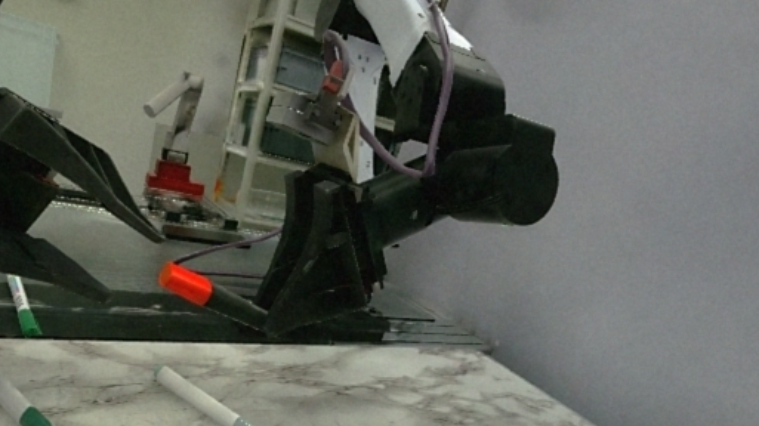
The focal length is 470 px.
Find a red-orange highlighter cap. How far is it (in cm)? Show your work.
Location: (173, 281)
Edge pixels: (161, 271), (209, 295)
Apparent size = √((209 − 161)² + (295 − 271)²) = 54 px
Physical size ≈ 3.8 cm
Distance = focal length × physical size / apparent size = 470 × 3.8 / 54 = 33.1 cm
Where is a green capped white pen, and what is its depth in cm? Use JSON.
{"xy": [12, 395], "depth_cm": 31.4}
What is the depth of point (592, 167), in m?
0.61
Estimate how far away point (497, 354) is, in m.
0.69
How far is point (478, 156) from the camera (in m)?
0.32
